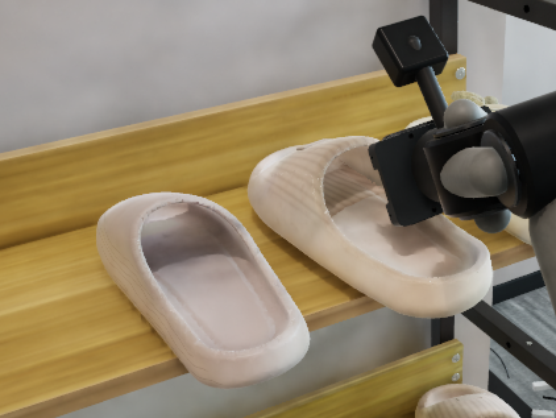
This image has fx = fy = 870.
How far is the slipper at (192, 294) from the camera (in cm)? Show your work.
True span ≈ 9.8 cm
Endpoints: (154, 327), (255, 242)
Span in pixels = √((255 - 154)² + (327 - 242)²) = 132 px
Distance = focal length · true span / span in pixels = 870 · 9.8 / 132 = 64.6 cm
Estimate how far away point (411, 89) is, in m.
0.89
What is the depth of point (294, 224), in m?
0.70
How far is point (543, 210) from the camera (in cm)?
48.5
